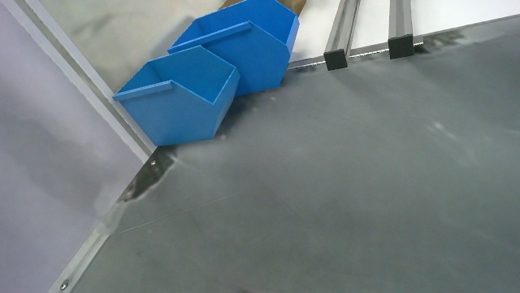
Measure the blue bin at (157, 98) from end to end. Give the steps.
Actual size ≈ 16.9 cm
Endpoints: (145, 134), (221, 58)
Apparent size = √((221 − 145)² + (134 − 58)²) = 107 px
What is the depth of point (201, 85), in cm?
50.0
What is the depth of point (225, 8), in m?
0.531
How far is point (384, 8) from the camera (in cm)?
54.8
